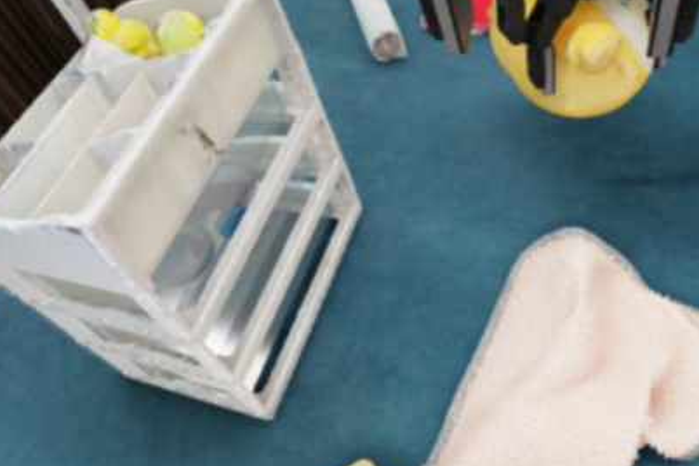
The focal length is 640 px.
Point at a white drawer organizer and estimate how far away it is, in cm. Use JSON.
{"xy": [124, 197], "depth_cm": 32.6}
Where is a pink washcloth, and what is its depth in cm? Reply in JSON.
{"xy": [569, 442], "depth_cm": 39.9}
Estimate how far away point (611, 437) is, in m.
0.395
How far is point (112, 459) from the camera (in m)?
0.493
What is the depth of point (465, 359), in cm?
48.0
